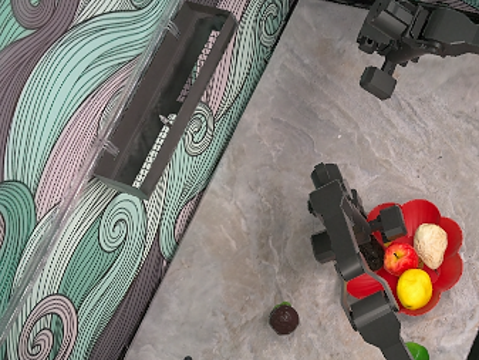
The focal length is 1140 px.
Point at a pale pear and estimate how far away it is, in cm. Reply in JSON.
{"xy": [427, 236], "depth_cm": 223.3}
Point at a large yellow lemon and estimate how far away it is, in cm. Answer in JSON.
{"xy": [420, 285], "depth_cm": 220.8}
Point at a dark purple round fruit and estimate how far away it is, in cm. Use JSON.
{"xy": [279, 322], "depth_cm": 229.5}
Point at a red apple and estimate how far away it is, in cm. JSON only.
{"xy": [398, 258], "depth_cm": 224.4}
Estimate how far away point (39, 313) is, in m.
2.231
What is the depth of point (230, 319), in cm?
240.2
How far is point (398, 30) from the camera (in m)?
1.984
